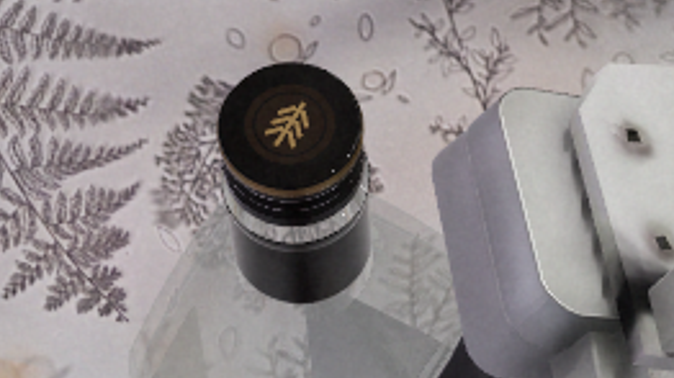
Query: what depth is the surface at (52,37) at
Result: about 4.1 feet
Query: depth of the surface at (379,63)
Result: about 4.0 feet
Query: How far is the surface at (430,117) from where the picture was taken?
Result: about 4.0 feet
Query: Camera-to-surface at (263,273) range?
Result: about 3.1 feet
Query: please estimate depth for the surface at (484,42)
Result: about 4.0 feet
